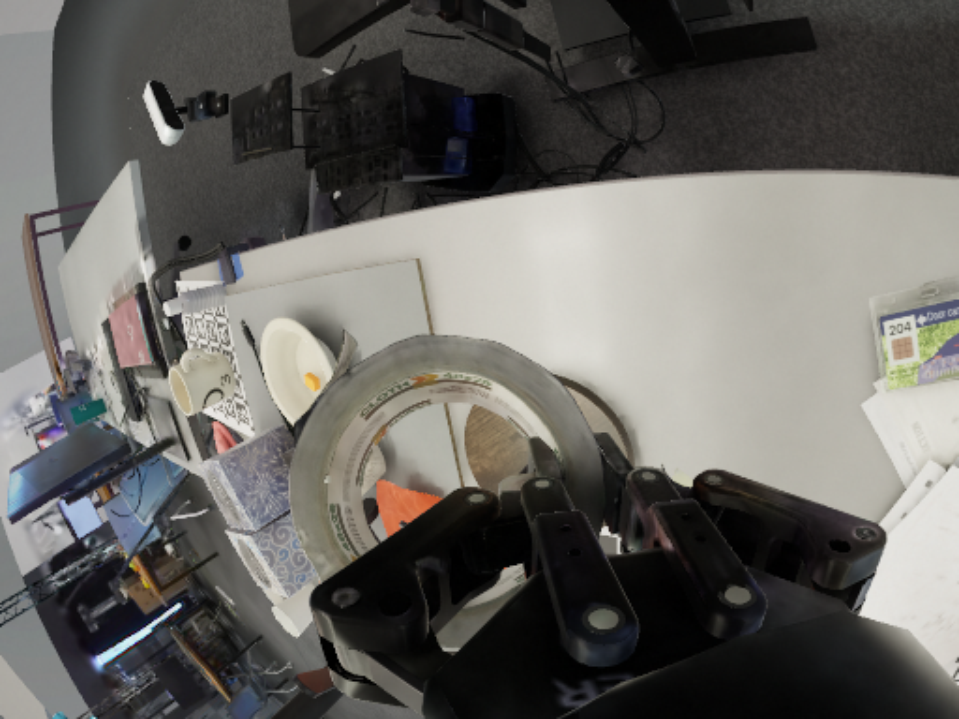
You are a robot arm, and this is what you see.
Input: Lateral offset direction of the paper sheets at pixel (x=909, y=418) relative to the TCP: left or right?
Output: Right
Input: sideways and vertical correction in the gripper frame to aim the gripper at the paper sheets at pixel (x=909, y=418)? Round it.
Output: 29 cm right, 2 cm down
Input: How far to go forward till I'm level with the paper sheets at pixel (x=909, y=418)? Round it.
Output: 7 cm
